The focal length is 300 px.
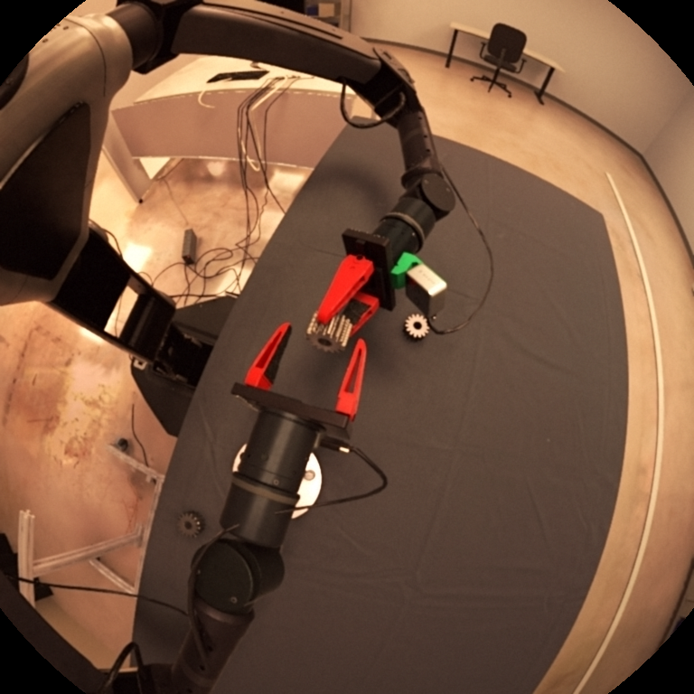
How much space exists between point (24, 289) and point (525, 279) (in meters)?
0.84

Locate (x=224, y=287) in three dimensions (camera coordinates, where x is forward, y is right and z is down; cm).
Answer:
(155.4, -68.3, -33.0)

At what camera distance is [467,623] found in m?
0.34

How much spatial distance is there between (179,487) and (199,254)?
159.2cm

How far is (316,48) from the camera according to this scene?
26.6cm

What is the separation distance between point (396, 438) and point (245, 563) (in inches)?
12.39

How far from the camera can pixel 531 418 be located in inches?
18.20

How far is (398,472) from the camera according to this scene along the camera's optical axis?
431mm

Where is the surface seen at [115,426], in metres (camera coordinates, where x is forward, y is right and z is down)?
(1.269, -1.284, 0.443)

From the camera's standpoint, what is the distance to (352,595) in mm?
360

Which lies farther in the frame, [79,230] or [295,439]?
[79,230]

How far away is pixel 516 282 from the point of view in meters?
0.55

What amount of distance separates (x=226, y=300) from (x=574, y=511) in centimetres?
130.5

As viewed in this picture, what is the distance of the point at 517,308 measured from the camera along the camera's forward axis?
533 millimetres

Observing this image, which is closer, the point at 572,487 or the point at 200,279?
the point at 572,487

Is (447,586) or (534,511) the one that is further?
(534,511)

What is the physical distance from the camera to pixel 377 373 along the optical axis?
0.48 meters
